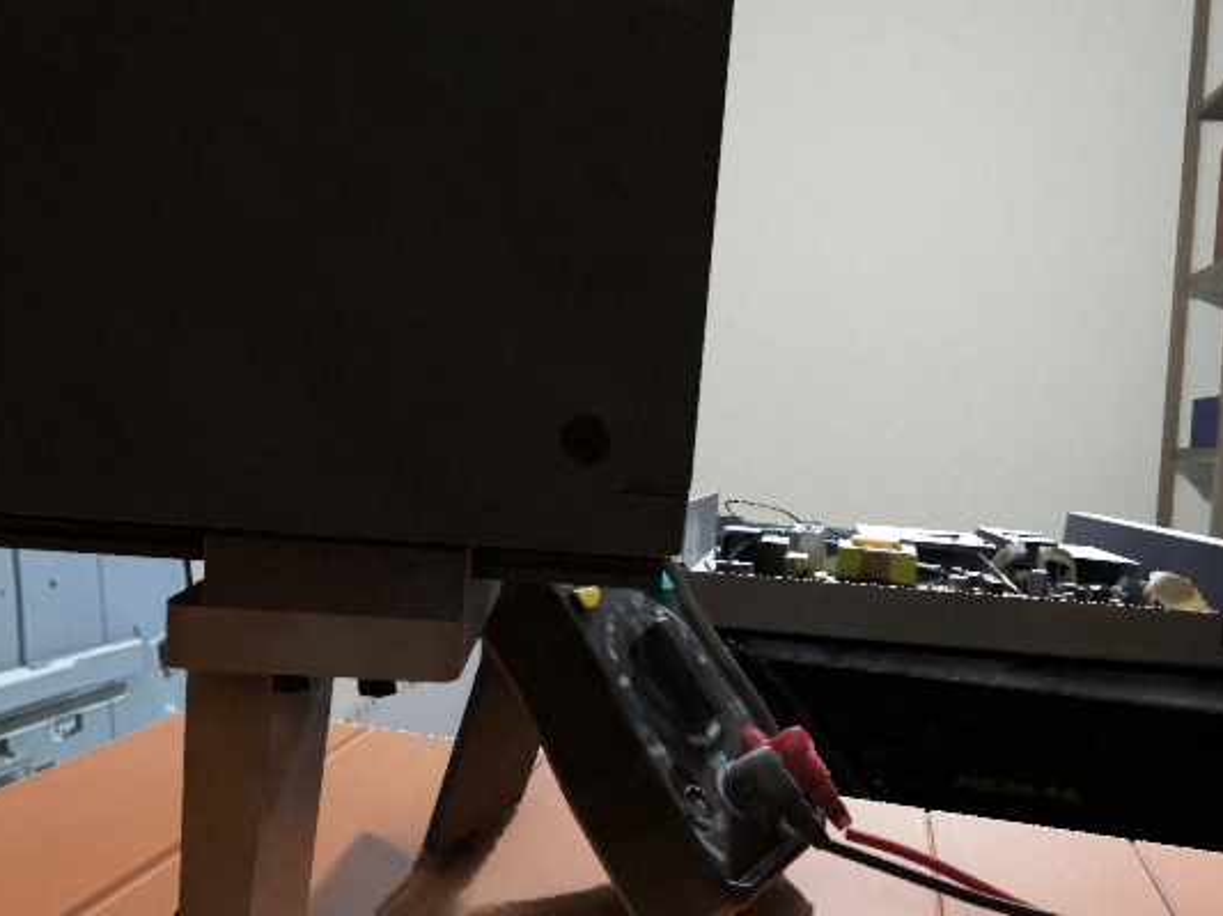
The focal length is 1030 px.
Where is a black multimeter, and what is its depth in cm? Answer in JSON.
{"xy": [641, 754], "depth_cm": 20.9}
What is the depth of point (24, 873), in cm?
21.6
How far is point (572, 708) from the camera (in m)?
0.218
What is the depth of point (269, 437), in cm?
9.0
